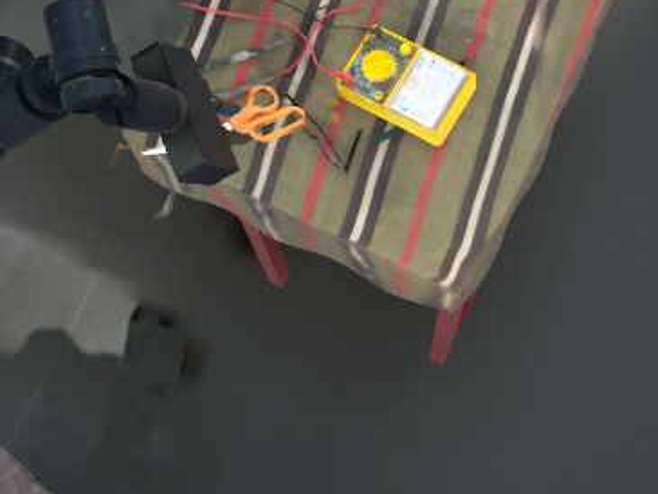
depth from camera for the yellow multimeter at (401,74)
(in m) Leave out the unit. 1.66
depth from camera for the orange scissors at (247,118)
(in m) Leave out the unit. 1.62
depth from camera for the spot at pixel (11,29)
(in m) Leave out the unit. 2.13
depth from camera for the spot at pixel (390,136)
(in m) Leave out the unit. 1.67
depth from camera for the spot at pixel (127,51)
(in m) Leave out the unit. 2.11
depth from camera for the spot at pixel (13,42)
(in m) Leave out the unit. 1.56
